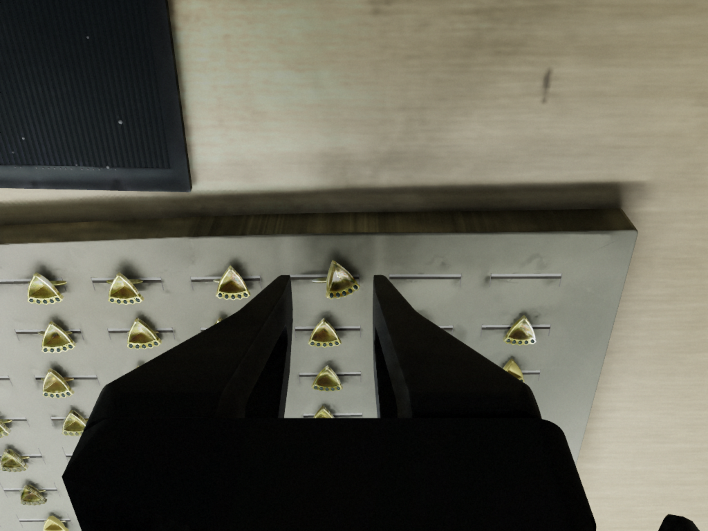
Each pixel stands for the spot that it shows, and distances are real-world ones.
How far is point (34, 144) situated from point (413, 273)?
10.7cm

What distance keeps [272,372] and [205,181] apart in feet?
0.189

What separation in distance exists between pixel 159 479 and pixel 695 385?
0.650 ft

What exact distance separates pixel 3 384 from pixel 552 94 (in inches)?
7.37

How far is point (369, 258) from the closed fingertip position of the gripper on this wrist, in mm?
14

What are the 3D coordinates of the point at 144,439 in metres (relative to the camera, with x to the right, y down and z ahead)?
(-0.030, 0.024, 0.088)

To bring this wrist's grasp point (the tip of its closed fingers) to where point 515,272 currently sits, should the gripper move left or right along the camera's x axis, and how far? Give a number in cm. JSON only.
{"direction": "right", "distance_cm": 5.1}

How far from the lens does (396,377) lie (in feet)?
0.365

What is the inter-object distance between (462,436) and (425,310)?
9.6 centimetres

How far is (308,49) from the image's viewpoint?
0.506 feet

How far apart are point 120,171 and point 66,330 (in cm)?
5.4

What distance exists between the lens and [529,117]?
6.47 inches

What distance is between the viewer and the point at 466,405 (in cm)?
9.2

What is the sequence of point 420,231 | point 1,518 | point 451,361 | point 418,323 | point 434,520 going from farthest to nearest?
point 1,518 → point 420,231 → point 418,323 → point 451,361 → point 434,520

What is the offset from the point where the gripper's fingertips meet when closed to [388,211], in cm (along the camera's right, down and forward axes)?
(1.6, -2.3, 0.8)

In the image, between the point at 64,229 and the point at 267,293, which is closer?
the point at 267,293

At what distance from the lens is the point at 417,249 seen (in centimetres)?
17.2

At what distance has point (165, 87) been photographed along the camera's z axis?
0.515 feet

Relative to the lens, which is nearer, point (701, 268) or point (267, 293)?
point (267, 293)

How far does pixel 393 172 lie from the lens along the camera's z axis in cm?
17.3

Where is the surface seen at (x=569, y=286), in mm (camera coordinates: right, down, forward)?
(61, 6, 179)

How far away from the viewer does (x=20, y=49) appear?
0.498 ft

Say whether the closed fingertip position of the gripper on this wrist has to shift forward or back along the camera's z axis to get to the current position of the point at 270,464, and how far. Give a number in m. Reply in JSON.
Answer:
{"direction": "back", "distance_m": 0.085}

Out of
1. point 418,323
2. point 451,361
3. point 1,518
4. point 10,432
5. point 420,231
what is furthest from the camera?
point 1,518

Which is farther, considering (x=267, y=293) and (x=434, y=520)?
(x=267, y=293)

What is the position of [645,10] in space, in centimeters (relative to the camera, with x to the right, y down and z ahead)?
(6.9, -6.1, 14.9)

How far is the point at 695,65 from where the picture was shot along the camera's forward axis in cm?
15.7
